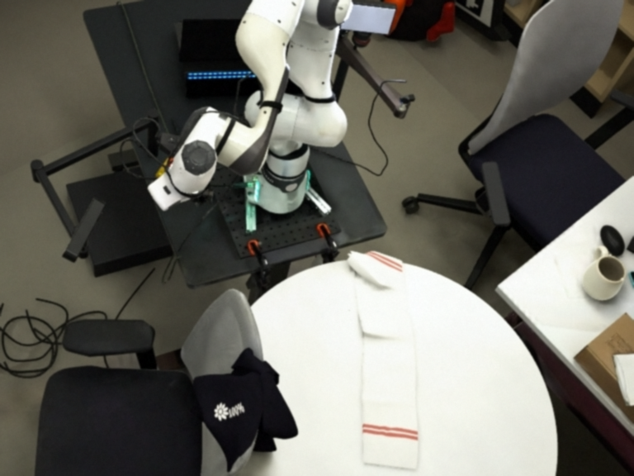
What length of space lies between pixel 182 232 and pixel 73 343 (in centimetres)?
41.2

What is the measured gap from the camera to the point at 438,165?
3.632m

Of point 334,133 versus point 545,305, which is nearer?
point 334,133

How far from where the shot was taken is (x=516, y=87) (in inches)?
107.86

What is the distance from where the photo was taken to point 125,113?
2.563m

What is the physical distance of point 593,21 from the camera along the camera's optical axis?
2.837 m

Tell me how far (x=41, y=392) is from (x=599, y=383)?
175.2cm

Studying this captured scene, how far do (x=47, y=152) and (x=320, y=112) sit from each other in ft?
5.312

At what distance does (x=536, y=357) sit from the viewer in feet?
8.249

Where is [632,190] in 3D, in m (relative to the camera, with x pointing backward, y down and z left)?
(-2.760, -0.151, -1.004)

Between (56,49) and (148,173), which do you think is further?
(56,49)

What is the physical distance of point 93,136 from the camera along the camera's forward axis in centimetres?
341.5

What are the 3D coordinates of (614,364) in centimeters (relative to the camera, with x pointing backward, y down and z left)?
(-232.2, 33.7, -79.6)

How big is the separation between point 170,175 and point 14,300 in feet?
4.599

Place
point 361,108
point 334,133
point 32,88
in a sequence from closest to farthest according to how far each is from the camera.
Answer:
1. point 334,133
2. point 32,88
3. point 361,108

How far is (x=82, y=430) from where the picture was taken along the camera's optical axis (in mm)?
2342

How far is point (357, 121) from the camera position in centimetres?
368.2
